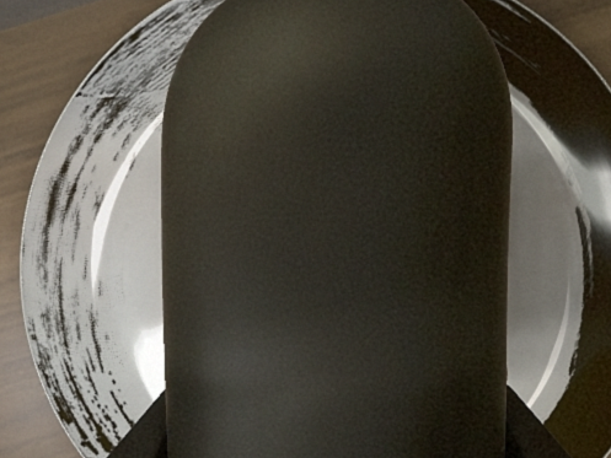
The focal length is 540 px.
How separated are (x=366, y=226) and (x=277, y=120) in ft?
0.07

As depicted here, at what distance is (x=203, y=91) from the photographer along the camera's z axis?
89mm

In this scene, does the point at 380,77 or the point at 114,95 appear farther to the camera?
the point at 114,95

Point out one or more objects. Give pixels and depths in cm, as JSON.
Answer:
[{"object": "dark glasses case", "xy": [342, 91], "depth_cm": 8.7}]

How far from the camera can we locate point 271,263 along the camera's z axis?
8.8cm

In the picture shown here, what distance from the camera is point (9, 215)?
0.24m

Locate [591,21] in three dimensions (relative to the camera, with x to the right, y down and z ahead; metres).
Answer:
(0.116, -0.084, 0.213)

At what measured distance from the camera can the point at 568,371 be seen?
226mm

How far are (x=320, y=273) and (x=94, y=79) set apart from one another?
0.16 metres

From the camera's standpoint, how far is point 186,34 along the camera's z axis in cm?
21.4

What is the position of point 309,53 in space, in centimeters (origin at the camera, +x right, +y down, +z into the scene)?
(0.1, -2.8, 8.7)

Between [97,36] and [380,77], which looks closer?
[380,77]

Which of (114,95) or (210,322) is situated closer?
(210,322)

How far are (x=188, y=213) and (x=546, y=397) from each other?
20.0cm

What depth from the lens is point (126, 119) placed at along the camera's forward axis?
0.22 metres

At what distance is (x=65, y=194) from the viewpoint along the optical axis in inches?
8.84

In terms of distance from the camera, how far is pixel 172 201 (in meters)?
0.09
